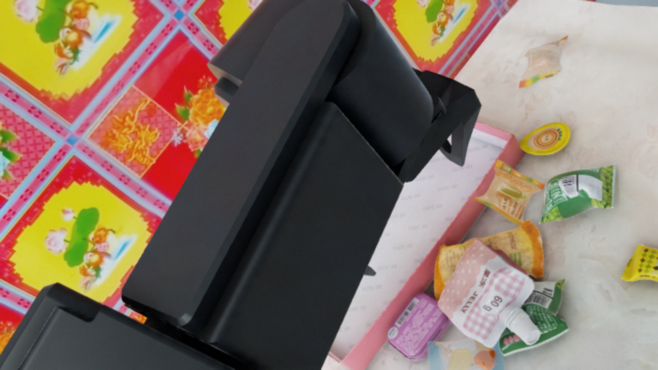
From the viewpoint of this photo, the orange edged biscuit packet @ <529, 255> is 575mm away.
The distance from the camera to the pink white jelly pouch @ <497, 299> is 543mm.
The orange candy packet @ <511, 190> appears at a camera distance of 627mm.
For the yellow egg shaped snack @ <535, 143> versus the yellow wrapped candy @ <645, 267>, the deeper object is the yellow egg shaped snack.
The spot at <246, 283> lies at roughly 227mm from the camera.
